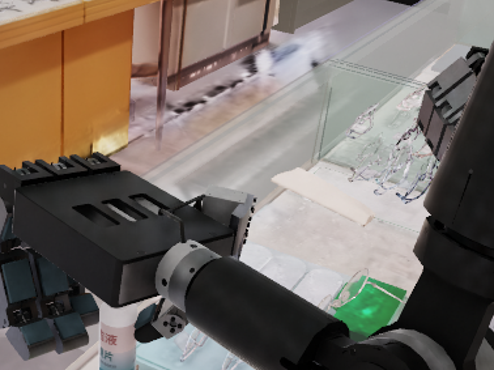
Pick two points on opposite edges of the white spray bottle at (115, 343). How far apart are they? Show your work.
Real size: about 3.1 cm
Endpoints: (99, 343), (137, 344)
Size in pixels = sqrt((137 - 99)^2 + (344 - 343)^2) = 38 px
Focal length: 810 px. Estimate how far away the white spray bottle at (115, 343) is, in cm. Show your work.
Depth = focal length * real size / size in pixels = 810 * 3.1 / 38 = 66.1 cm
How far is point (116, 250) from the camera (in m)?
0.500
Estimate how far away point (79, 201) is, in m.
0.557
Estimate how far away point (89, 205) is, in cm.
55.8
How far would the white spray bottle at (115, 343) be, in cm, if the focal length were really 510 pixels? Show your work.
Depth = focal length * real size / size in pixels = 510 * 3.1 / 38 = 41.6 cm
